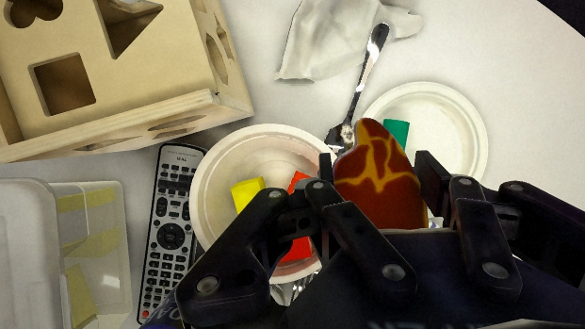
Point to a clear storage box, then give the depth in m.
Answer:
(98, 258), 0.295 m

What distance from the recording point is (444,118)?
31.0cm

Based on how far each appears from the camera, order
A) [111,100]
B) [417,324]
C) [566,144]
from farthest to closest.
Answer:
[566,144], [111,100], [417,324]

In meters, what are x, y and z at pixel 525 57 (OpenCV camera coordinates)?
(0.269, -0.124, 0.299)

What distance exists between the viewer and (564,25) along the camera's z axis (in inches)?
11.48

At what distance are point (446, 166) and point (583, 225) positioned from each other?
24.8cm

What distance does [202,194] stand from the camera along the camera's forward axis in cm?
28.5

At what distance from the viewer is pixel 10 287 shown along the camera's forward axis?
0.751 ft

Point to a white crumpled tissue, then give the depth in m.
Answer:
[327,24], 0.292 m

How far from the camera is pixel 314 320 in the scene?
6.9 cm

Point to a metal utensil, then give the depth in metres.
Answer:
(334, 138), 0.321 metres

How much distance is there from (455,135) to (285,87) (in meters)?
0.203

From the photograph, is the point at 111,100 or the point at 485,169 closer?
the point at 111,100

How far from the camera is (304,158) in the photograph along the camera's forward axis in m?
0.320

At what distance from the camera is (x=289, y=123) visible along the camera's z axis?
1.066ft

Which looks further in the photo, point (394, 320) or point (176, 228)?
point (176, 228)

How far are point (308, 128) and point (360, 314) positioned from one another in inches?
10.51

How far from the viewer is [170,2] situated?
0.191 meters

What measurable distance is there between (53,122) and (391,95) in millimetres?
286

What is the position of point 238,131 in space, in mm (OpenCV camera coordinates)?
(-48, -31, 269)
